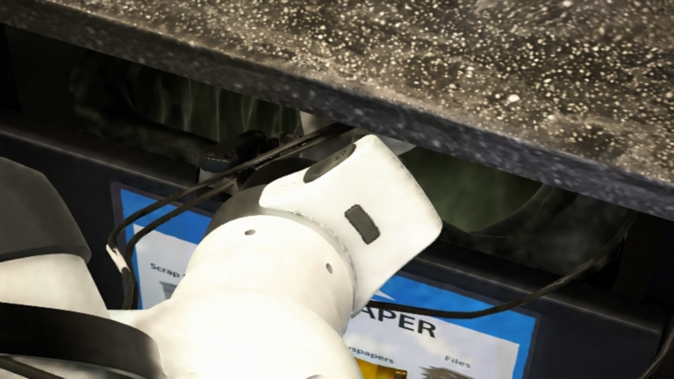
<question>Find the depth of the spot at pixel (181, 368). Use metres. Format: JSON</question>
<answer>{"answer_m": 0.678}</answer>
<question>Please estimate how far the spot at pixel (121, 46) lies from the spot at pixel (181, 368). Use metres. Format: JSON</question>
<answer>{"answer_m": 0.498}</answer>
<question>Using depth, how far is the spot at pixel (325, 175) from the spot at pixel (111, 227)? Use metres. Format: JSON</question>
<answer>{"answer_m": 0.359}</answer>
